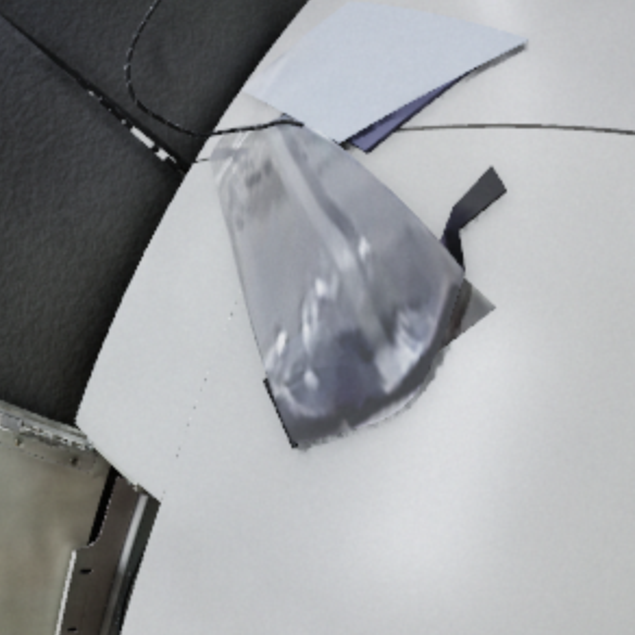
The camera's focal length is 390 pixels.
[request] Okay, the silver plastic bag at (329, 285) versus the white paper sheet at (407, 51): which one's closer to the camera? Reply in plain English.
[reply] That would be the silver plastic bag.
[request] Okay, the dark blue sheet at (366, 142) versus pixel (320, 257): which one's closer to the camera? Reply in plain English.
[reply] That would be pixel (320, 257).
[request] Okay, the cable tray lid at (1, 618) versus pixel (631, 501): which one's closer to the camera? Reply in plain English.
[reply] That would be pixel (631, 501).
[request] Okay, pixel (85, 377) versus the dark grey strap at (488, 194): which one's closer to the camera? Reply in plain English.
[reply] That would be the dark grey strap at (488, 194).
